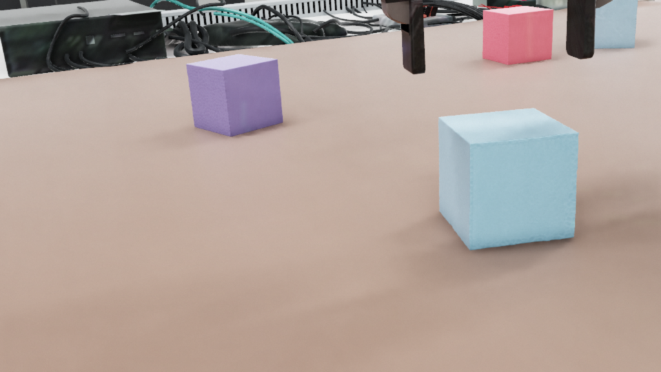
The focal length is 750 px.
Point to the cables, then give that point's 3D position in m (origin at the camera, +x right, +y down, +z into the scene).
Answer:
(201, 47), at (-0.199, -0.213, 1.153)

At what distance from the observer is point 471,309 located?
0.34 metres

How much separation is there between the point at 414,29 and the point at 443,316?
0.477ft

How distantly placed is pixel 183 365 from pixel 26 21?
3.181ft

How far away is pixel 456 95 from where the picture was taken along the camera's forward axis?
2.493ft

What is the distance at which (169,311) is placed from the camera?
36.0 centimetres

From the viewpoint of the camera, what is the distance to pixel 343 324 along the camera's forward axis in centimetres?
33.8

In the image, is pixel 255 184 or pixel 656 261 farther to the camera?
pixel 255 184

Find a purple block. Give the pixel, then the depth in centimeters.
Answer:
[241, 79], 65.5 centimeters

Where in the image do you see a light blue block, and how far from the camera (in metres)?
(508, 190), 0.395 metres

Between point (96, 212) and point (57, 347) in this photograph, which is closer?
point (57, 347)

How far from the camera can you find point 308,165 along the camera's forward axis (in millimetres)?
567

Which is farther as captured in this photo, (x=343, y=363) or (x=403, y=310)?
(x=403, y=310)

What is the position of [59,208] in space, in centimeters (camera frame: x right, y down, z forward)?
(-18.5, 1.6, 51.0)

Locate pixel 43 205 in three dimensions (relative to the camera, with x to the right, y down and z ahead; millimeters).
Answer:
(-199, 13, 520)

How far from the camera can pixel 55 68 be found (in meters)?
1.08

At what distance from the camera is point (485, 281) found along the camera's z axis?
36.8 cm

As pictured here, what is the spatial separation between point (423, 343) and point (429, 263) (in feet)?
0.26

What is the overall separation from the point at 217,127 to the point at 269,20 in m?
0.66

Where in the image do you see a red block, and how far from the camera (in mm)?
(517,33), 884 mm

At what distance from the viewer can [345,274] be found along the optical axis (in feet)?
1.27
